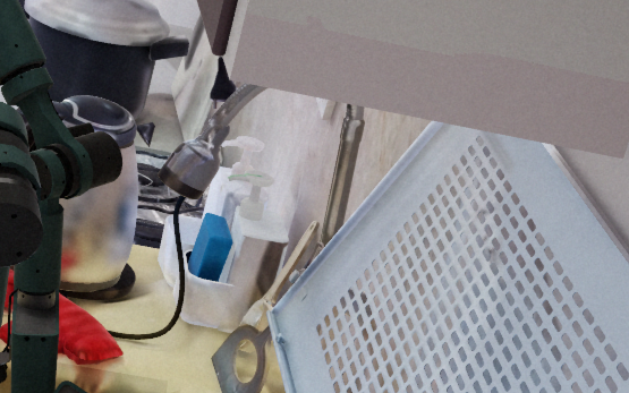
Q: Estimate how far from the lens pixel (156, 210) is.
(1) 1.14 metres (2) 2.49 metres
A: (2)
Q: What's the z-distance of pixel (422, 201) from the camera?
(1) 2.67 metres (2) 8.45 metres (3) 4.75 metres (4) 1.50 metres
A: (4)
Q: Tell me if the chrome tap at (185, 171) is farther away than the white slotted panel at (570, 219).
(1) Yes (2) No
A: (1)
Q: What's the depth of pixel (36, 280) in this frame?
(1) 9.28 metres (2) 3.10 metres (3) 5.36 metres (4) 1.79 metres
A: (4)
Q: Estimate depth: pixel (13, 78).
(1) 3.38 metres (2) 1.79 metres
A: (2)
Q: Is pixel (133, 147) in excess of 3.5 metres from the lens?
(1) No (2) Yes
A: (1)
